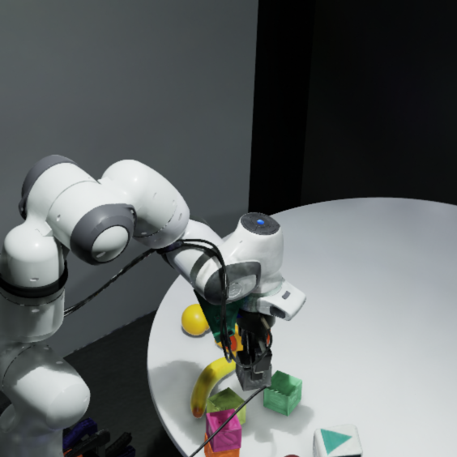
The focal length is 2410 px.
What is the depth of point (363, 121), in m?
5.638
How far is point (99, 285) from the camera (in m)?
5.662
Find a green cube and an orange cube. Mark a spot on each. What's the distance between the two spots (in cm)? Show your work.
Green cube: at (289, 395), depth ≈ 455.1 cm
Orange cube: at (232, 455), depth ≈ 445.6 cm
Gap across the image ≈ 15.0 cm
Depth gap = 455.1 - 445.6 = 9.5 cm
Straight-line distance = √(gap across the image² + depth gap²) = √(15.0² + 9.5²) = 17.8 cm
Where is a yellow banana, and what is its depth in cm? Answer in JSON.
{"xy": [211, 379], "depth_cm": 460.4}
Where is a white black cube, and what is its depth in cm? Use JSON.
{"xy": [343, 454], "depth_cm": 441.0}
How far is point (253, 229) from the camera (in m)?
4.189
